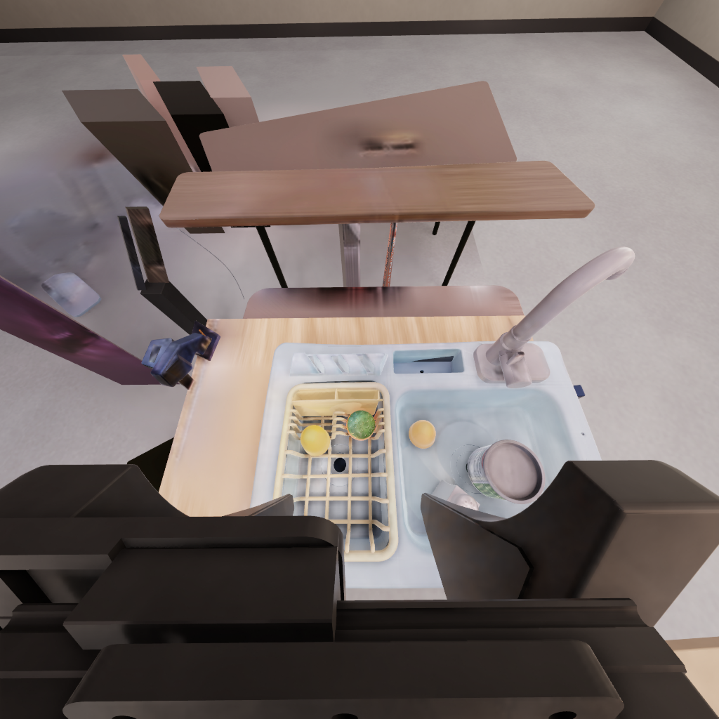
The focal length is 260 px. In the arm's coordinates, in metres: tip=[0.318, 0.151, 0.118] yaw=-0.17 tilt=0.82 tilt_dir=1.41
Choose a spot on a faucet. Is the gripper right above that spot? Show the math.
Faucet: pixel (519, 378)
Where the gripper would land: (360, 488)
Offset right in the picture ≈ 0.176 m
Offset up in the picture ≈ 0.108 m
Picture right, in the arm's axes = (cos(yaw), sin(yaw)) = (cos(-0.17), sin(-0.17)) = (0.986, -0.169)
Picture up, in the arm's axes = (-sin(yaw), cos(yaw)) = (0.169, 0.986)
Move = offset right × picture right + offset up × picture up = 0.176 × (0.986, -0.169) + 0.108 × (0.169, 0.986) = (0.192, 0.077) m
Goal = tip + move = (0.318, 0.151) + (0.192, 0.077) = (0.510, 0.228) m
Distance to move = √(0.192² + 0.077²) = 0.207 m
Lined up (within 0.02 m)? 0.207 ≥ 0.02, so no
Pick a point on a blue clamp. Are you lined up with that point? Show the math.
Blue clamp: pixel (163, 361)
Where the gripper would land: (360, 488)
Offset right in the picture ≈ -0.275 m
Offset up in the picture ≈ 0.163 m
Picture right, in the arm's axes = (cos(yaw), sin(yaw)) = (cos(-0.17), sin(-0.17)) = (0.986, -0.169)
Picture up, in the arm's axes = (-sin(yaw), cos(yaw)) = (0.169, 0.986)
Move = offset right × picture right + offset up × picture up = -0.275 × (0.986, -0.169) + 0.163 × (0.169, 0.986) = (-0.244, 0.207) m
Goal = tip + move = (0.318, 0.151) + (-0.244, 0.207) = (0.074, 0.358) m
Distance to move = √((-0.244)² + 0.207²) = 0.320 m
Lined up (within 0.02 m)? 0.320 ≥ 0.02, so no
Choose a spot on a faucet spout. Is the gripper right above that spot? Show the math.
Faucet spout: pixel (538, 317)
Where the gripper would land: (360, 488)
Offset right in the picture ≈ 0.173 m
Offset up in the picture ≈ 0.149 m
Picture right, in the arm's axes = (cos(yaw), sin(yaw)) = (cos(-0.17), sin(-0.17)) = (0.986, -0.169)
Picture up, in the arm's axes = (-sin(yaw), cos(yaw)) = (0.169, 0.986)
Move = offset right × picture right + offset up × picture up = 0.173 × (0.986, -0.169) + 0.149 × (0.169, 0.986) = (0.196, 0.118) m
Goal = tip + move = (0.318, 0.151) + (0.196, 0.118) = (0.514, 0.269) m
Distance to move = √(0.196² + 0.118²) = 0.229 m
Lined up (within 0.02 m)? 0.229 ≥ 0.02, so no
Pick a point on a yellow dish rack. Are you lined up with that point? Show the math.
Yellow dish rack: pixel (352, 401)
Where the gripper would land: (360, 488)
Offset right in the picture ≈ -0.008 m
Offset up in the picture ≈ 0.099 m
Picture right, in the arm's axes = (cos(yaw), sin(yaw)) = (cos(-0.17), sin(-0.17)) = (0.986, -0.169)
Picture up, in the arm's axes = (-sin(yaw), cos(yaw)) = (0.169, 0.986)
Move = offset right × picture right + offset up × picture up = -0.008 × (0.986, -0.169) + 0.099 × (0.169, 0.986) = (0.009, 0.099) m
Goal = tip + move = (0.318, 0.151) + (0.009, 0.099) = (0.327, 0.250) m
Distance to move = √(0.009² + 0.099²) = 0.099 m
Lined up (within 0.02 m)? 0.099 ≥ 0.02, so no
